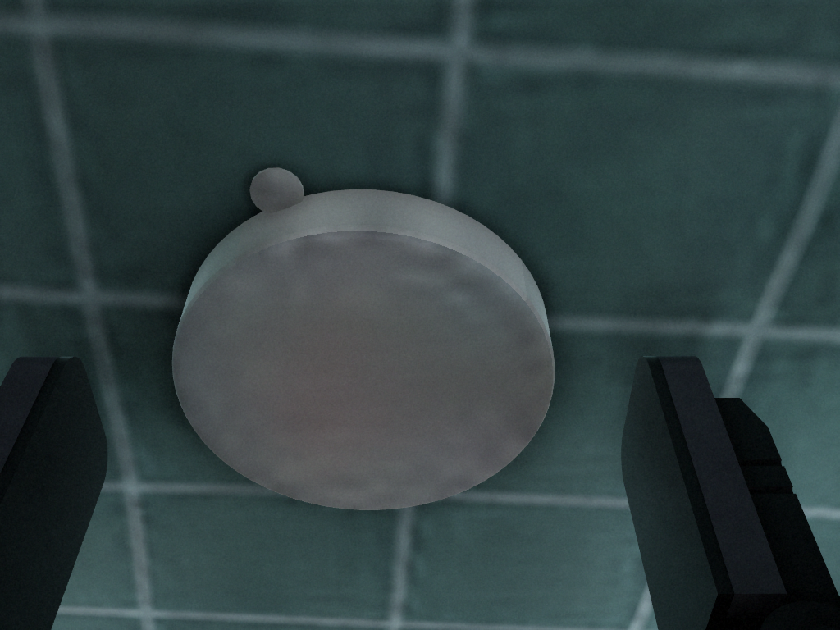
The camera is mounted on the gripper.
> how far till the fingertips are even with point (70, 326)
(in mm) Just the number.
11
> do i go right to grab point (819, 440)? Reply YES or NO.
YES
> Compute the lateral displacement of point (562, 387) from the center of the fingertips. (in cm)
right 2.9
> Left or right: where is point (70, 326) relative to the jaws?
left
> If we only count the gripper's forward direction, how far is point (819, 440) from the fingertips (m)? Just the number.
0.012
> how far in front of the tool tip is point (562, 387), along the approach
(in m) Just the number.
0.011
